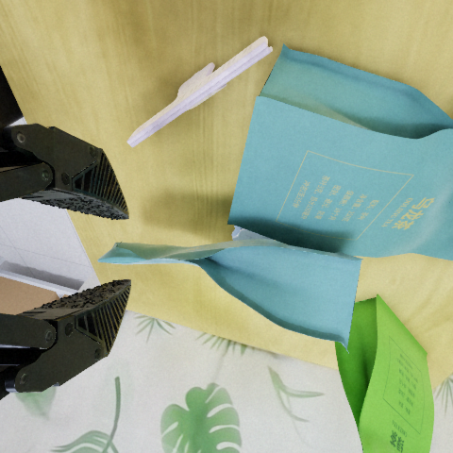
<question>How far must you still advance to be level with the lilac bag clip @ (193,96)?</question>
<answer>2.1 inches.</answer>
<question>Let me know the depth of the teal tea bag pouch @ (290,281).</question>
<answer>10.0 inches.</answer>
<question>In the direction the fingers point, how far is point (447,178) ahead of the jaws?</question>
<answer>2.4 inches.</answer>
